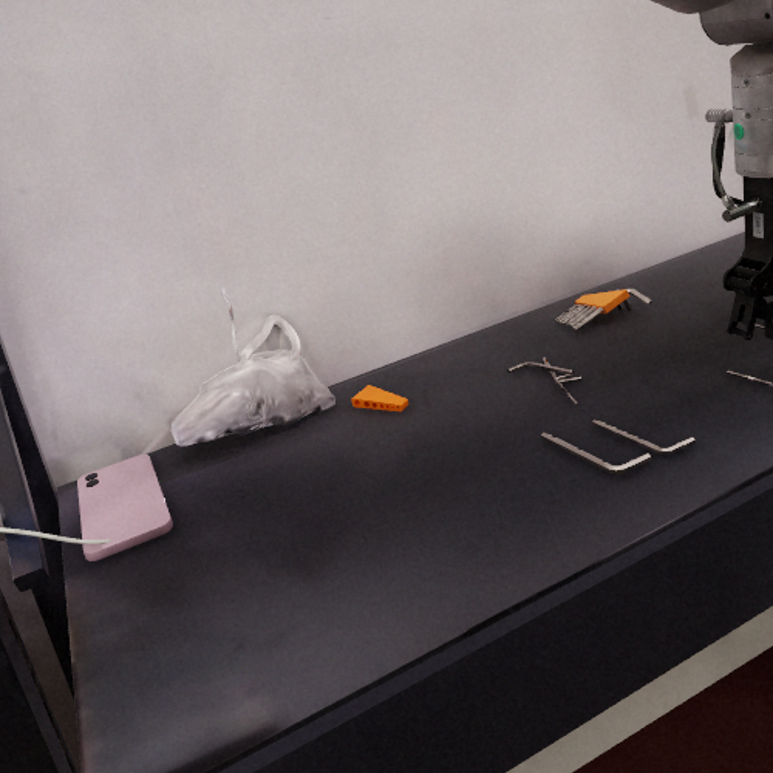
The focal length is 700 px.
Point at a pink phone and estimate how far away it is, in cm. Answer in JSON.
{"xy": [121, 515], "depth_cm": 58.0}
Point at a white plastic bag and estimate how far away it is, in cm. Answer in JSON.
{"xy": [299, 391], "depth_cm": 68.9}
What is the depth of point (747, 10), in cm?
47.0
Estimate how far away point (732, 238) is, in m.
0.948
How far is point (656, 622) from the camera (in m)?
0.428
